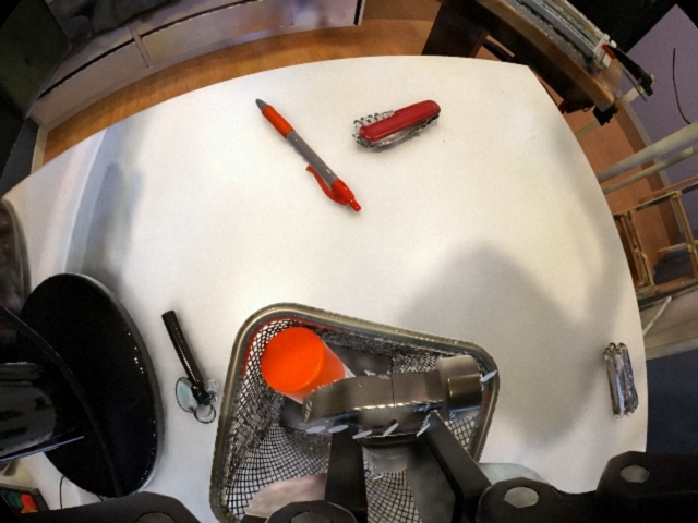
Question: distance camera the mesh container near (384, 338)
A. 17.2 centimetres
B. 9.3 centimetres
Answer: B

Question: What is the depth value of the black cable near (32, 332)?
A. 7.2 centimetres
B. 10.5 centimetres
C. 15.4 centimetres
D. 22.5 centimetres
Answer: B

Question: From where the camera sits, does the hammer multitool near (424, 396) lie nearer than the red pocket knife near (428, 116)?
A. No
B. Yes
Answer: B

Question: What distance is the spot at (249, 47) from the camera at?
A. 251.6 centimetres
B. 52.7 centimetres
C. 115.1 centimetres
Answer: C

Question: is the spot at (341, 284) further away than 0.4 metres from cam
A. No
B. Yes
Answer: A

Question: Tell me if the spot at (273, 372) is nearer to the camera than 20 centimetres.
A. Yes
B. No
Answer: A

